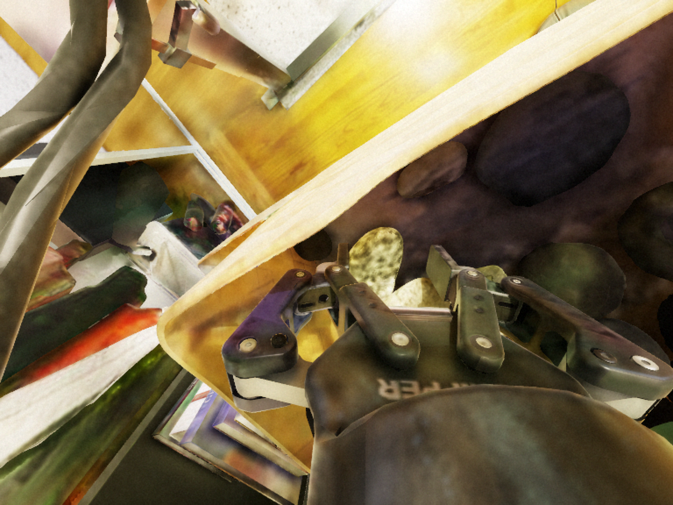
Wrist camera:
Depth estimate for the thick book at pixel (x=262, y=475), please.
Roughly 0.337 metres from the viewpoint.

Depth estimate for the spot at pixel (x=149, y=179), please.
Roughly 1.489 metres from the viewpoint.

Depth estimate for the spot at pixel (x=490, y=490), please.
Roughly 0.029 metres from the viewpoint.

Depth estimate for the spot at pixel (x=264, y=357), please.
Roughly 0.073 metres from the viewpoint.

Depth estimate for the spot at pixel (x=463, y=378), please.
Roughly 0.069 metres from the viewpoint.

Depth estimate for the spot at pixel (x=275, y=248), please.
Roughly 0.071 metres from the viewpoint.

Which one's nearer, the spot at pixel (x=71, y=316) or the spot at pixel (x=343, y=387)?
The spot at pixel (x=343, y=387) is nearer.

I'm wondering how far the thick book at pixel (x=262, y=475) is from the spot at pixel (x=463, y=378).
Approximately 0.415 metres.

